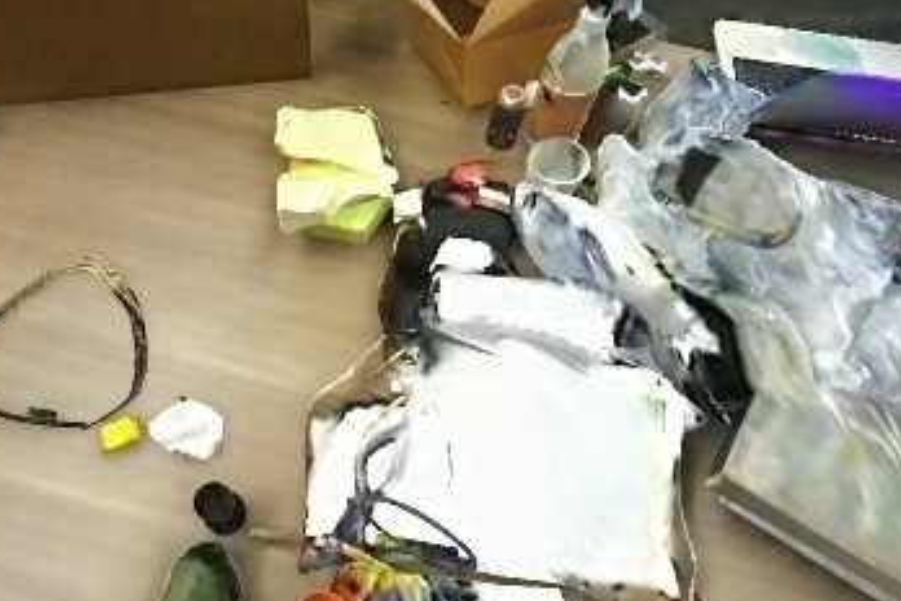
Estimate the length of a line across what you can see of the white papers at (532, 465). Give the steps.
Physical span ≈ 37.4 cm
Opposite edges: (314, 396), (683, 513)
Apparent span = √((683 - 314)² + (513 - 396)²) = 387 px
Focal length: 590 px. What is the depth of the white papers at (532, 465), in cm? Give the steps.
Depth = focal length · physical span / apparent span = 590 · 37.4 / 387 = 57.0 cm
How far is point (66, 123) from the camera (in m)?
0.80
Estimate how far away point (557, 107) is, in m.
0.74
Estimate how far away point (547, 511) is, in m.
0.56
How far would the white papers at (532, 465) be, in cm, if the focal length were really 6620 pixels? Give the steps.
Depth = focal length · physical span / apparent span = 6620 · 37.4 / 387 = 639.8 cm
